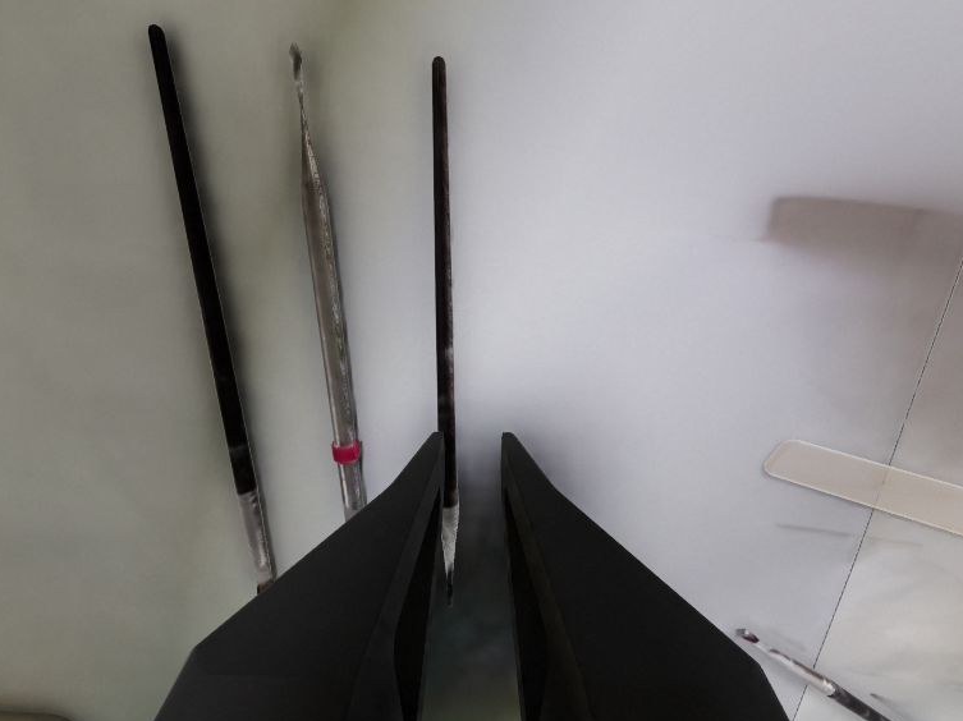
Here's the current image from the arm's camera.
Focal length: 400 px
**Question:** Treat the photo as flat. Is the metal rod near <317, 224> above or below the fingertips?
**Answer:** above

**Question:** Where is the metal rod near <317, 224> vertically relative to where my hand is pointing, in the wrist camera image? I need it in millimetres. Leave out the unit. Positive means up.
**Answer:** 61

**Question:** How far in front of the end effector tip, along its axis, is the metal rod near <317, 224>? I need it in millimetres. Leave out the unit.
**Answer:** 14

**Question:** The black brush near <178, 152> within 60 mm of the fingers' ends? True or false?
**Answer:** false

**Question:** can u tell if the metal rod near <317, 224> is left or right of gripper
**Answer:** left

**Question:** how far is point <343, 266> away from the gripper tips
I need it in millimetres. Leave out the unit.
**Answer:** 63

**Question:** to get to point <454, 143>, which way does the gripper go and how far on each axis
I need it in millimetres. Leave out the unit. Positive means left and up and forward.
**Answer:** (6, 79, 24)

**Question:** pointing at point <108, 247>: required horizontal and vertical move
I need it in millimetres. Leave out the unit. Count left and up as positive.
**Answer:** (101, 53)

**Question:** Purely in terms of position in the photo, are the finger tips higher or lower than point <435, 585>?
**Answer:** higher

